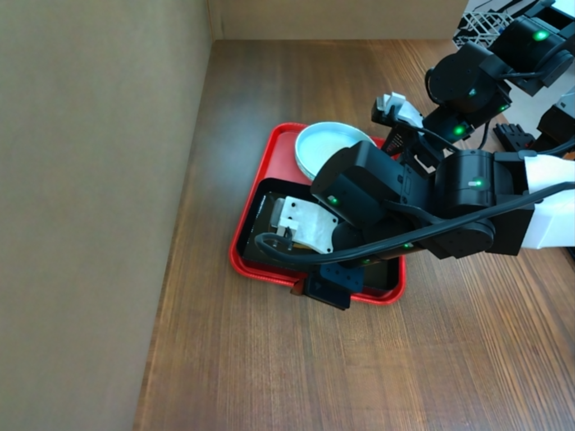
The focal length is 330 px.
**In this photo, does the surface at (x=58, y=51) lie less than 40 centimetres from the point the shot was taken from? Return a boolean.**
true

**In this photo, does the surface at (x=562, y=49) lie less than 21 centimetres from the point the shot was taken from? Return a boolean.**
false

**In this photo, does the surface at (x=398, y=380) lie less than 80 centimetres from the point the shot was taken from? Return a boolean.**
true

**In this photo, does the surface at (x=74, y=193) lie less than 20 centimetres from the point the shot was taken from? Return a boolean.**
false

